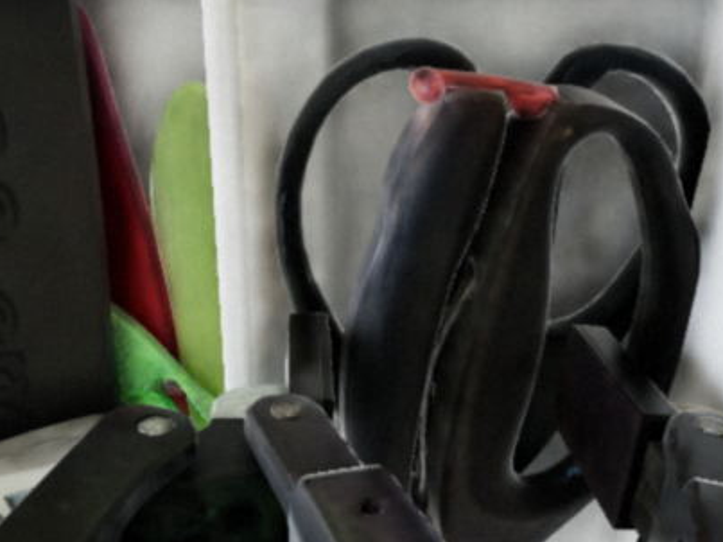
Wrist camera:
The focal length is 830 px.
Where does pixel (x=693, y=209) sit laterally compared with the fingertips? Approximately 4.9 cm to the right.
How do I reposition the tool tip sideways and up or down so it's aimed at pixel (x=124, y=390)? The offset is 7.3 cm to the left and 2.8 cm down.
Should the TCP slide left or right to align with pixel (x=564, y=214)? I'd say right.
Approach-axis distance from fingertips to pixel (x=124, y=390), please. 3.8 cm along the approach axis.
